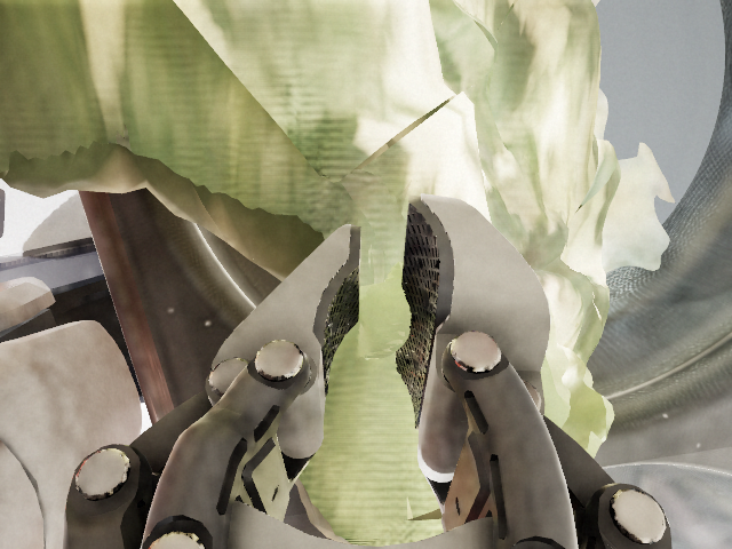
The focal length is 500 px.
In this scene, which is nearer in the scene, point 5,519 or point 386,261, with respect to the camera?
point 386,261

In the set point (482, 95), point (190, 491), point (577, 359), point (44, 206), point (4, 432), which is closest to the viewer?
point (190, 491)

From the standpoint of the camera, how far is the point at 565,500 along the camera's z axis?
6.4cm

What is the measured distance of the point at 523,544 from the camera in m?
0.062

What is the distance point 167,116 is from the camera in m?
0.172

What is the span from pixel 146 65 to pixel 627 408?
0.315 meters

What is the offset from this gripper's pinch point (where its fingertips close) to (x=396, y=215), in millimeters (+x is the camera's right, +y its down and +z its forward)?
(6, -9, 38)

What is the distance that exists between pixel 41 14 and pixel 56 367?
0.324 metres

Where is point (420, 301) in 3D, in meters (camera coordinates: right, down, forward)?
(0.012, 0.006, 0.108)

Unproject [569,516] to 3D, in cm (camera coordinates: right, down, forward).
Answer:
(2.6, 3.0, 6.3)

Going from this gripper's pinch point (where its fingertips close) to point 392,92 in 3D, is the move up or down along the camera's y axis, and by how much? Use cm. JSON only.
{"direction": "up", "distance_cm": 4.4}

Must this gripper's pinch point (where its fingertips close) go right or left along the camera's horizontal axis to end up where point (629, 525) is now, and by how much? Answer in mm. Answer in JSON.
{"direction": "right", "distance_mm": 35}

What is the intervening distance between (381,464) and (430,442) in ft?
0.210

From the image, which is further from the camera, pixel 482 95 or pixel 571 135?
pixel 571 135

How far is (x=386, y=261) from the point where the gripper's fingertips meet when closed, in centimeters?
5.6

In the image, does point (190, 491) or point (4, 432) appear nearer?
point (190, 491)

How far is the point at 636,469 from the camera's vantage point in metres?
0.449

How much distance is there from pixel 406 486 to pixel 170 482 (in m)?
0.109

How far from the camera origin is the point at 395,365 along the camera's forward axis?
0.139m

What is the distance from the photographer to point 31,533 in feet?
1.097

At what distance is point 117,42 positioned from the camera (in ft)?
0.522

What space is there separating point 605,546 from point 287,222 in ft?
0.476

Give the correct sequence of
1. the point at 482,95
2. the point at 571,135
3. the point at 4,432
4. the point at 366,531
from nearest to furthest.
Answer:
the point at 366,531 < the point at 482,95 < the point at 571,135 < the point at 4,432

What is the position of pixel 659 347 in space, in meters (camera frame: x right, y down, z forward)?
(0.206, 0.051, 0.352)

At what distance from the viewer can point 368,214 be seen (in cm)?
17.5

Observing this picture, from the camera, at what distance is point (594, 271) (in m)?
0.300

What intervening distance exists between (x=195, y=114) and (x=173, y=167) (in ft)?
0.075
